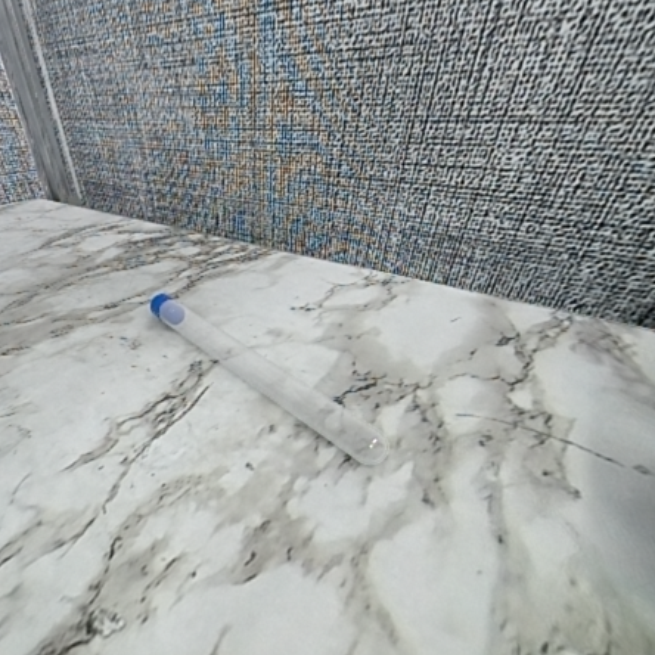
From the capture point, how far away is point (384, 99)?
33.1 centimetres

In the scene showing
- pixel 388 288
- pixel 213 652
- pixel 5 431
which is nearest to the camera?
pixel 213 652

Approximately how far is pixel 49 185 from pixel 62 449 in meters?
0.563

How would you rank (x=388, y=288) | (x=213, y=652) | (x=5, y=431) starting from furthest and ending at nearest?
(x=388, y=288) > (x=5, y=431) > (x=213, y=652)

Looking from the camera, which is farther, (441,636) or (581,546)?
(581,546)

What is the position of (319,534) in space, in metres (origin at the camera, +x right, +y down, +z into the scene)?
(-0.005, 0.068, 0.108)

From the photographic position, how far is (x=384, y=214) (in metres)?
0.367

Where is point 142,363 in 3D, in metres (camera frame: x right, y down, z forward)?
(-0.102, 0.020, 0.167)

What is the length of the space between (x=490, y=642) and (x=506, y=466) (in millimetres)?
64

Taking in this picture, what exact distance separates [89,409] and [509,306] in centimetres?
26.4

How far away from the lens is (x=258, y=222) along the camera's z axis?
1.382 feet

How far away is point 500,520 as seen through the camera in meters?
0.126

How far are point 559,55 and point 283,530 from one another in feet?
1.087

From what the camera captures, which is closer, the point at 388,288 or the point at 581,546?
the point at 581,546

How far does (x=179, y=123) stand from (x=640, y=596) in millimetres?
503

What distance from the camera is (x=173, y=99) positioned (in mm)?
398

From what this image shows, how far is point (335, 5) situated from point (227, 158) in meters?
0.159

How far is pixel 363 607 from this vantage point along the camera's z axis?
93 millimetres

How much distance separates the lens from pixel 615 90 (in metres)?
0.288

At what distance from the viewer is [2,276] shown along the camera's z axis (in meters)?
0.235

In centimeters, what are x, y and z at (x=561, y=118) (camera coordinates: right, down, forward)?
(14.2, -13.3, 30.1)

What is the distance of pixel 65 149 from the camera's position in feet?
1.639
